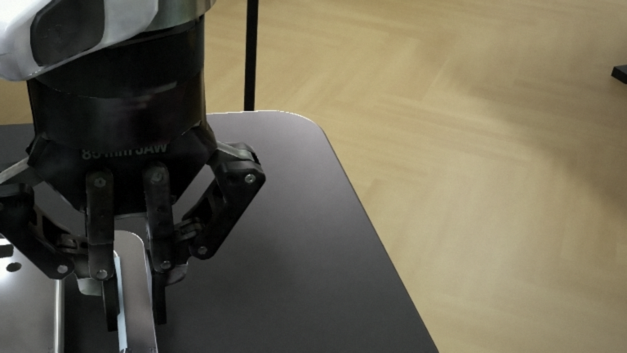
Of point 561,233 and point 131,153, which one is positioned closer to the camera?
point 131,153

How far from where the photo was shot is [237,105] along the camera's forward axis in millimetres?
2227

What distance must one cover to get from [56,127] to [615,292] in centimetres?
155.2

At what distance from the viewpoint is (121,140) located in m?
0.312

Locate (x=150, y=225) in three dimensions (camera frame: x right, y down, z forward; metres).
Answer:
(-0.078, 0.024, 0.363)

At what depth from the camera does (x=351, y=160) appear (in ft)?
6.610

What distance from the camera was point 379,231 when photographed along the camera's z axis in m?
1.761

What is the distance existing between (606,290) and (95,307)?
1.427 meters

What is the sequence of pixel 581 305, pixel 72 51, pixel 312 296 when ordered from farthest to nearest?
1. pixel 581 305
2. pixel 312 296
3. pixel 72 51

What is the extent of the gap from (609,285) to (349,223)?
1298 millimetres

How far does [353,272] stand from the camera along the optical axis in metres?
0.492

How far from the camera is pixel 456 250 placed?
1.723 m

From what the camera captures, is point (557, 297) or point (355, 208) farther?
point (557, 297)

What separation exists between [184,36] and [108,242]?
115 mm

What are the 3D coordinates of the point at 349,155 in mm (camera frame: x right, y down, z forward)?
(97, -56, 2035)

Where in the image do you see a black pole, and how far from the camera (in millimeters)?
[250,38], 1491 millimeters

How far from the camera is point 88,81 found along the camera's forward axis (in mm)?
294

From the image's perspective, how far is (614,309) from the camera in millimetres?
1594
